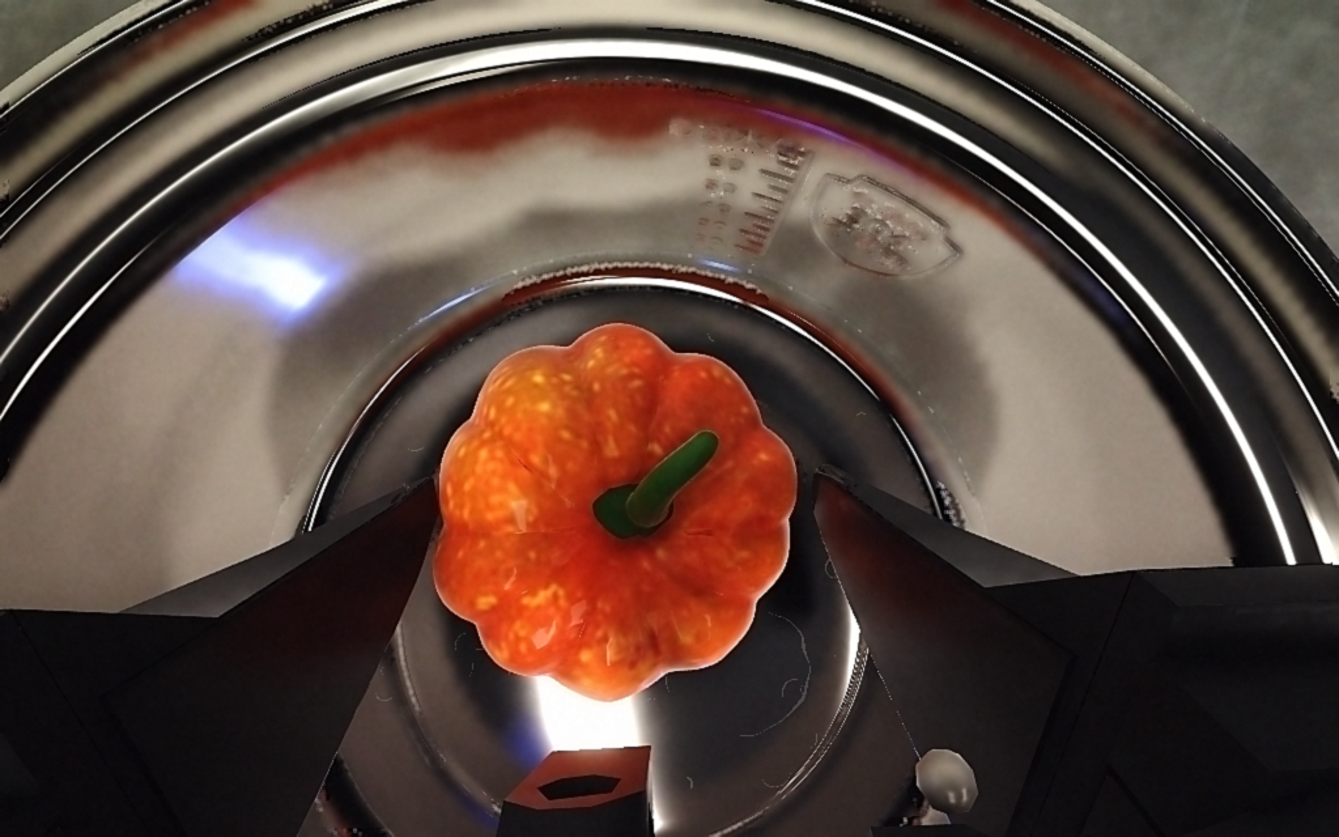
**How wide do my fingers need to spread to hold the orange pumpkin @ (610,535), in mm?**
70 millimetres.

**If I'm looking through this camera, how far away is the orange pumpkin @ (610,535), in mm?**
109 millimetres.

